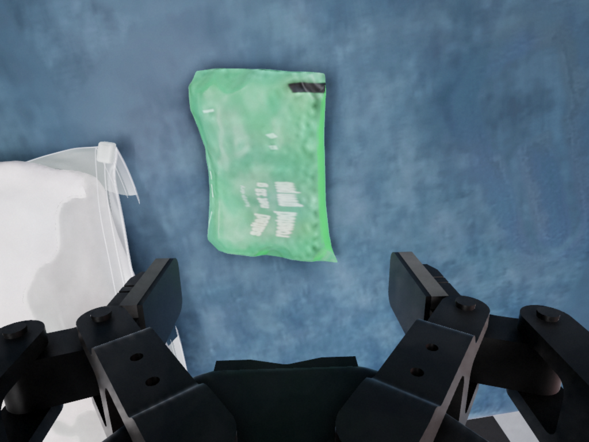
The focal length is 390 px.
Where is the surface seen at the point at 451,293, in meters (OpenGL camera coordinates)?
(0.048, -0.022, -0.121)

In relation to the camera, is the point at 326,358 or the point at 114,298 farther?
the point at 114,298

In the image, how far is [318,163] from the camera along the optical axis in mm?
196

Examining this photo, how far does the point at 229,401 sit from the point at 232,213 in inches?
5.42

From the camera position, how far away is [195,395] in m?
0.064

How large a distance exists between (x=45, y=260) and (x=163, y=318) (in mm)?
90

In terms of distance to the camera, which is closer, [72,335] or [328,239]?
[72,335]

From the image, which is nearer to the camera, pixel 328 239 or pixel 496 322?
pixel 496 322

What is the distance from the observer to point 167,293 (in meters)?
0.133

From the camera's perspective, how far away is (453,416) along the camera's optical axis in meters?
0.086

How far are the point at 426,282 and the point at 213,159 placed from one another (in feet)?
0.394

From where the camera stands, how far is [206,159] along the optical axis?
19.8 cm

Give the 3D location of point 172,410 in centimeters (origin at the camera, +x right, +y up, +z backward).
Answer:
(-1.9, -2.9, -6.1)

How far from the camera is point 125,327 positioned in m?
0.097

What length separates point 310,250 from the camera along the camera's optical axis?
0.687ft

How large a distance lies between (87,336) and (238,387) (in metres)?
0.042

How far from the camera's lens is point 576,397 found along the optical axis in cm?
7.9
